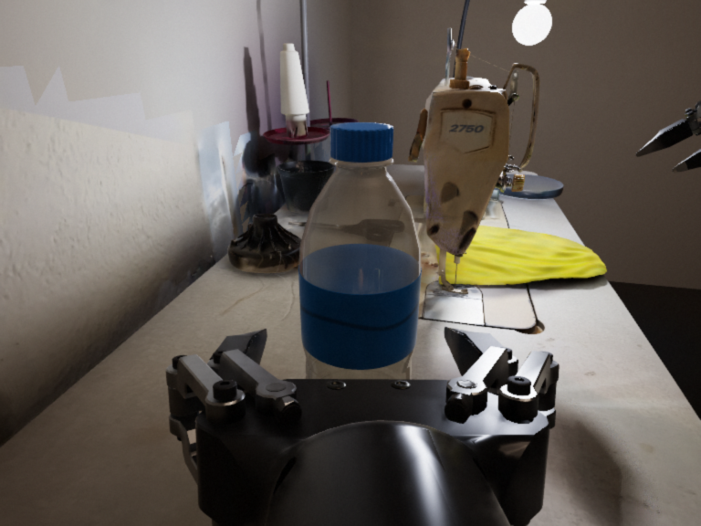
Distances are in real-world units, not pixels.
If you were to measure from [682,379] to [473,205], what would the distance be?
1.616 metres

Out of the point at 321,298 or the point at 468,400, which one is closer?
the point at 468,400

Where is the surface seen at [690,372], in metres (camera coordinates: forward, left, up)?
(1.668, -1.226, -0.393)

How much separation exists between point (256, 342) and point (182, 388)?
57 mm

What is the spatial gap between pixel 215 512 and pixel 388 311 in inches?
4.96

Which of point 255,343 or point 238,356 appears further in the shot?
point 255,343

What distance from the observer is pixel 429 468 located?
8.0 cm

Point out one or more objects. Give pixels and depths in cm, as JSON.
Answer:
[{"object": "sewing machine slide plate", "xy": [464, 310], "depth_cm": 51.5}, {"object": "black ribbed dome", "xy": [251, 248], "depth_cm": 59.7}, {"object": "clear water bottle", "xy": [365, 331], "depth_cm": 22.4}, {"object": "white thread cone", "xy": [288, 87], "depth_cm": 81.8}, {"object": "beige sewing machine", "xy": [481, 129], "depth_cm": 45.2}]

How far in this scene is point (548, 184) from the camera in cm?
95.9

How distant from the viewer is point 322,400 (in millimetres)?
131

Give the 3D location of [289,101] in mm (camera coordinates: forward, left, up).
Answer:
(826, 108, 288)

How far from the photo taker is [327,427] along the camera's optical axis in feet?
0.380

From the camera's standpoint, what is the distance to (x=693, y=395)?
1551 mm

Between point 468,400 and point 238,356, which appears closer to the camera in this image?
point 468,400

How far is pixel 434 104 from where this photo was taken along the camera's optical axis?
45.4 cm

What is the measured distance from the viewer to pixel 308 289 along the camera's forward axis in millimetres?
229

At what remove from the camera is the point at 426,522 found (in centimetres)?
6.6

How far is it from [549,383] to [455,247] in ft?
1.194
